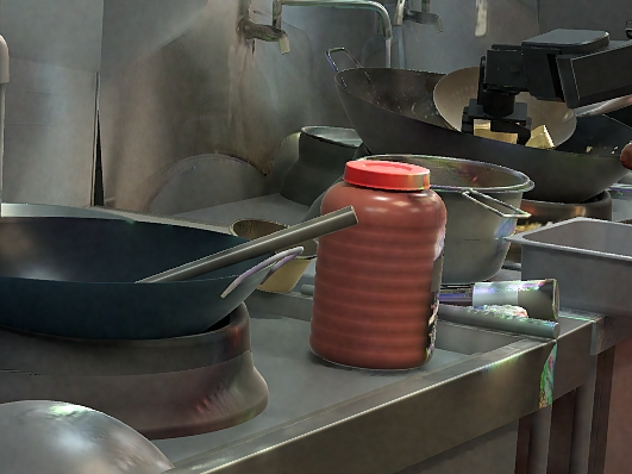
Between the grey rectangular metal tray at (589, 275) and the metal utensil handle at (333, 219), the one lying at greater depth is the grey rectangular metal tray.
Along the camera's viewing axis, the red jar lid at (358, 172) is 3.26 m out.
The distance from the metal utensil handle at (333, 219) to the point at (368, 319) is 0.30 m.
